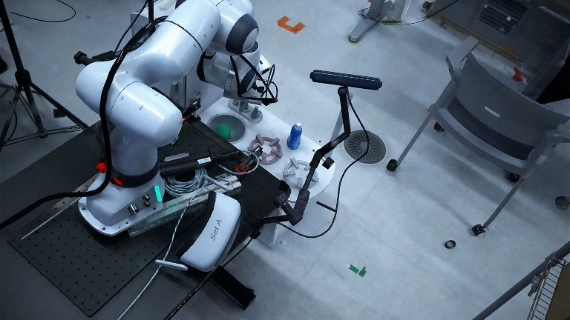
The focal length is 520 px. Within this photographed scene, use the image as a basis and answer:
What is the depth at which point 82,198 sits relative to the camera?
1.343 m

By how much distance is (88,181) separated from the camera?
1449 millimetres

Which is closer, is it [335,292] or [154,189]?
[154,189]

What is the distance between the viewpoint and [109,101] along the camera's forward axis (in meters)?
1.086

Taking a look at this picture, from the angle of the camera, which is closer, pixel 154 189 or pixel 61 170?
pixel 154 189

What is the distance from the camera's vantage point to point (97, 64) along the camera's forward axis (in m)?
1.123

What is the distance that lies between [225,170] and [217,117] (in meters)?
0.593

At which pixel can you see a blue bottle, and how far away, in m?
(297, 135), 1.984 m

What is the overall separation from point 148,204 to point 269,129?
0.850 metres

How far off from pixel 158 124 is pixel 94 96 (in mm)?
156

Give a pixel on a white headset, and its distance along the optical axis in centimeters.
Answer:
[218, 214], 131.2 centimeters

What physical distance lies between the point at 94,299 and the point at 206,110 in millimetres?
1010

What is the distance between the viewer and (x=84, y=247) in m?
1.330

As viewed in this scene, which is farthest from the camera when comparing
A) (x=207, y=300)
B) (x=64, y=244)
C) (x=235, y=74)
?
(x=207, y=300)

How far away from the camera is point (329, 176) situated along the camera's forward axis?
2000mm

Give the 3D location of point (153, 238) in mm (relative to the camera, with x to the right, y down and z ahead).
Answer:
(-347, 206, 1378)

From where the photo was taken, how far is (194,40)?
114.5 cm

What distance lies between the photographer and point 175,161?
1476 mm

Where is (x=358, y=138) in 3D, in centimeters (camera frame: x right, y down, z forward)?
(38.2, -11.5, 273.4)
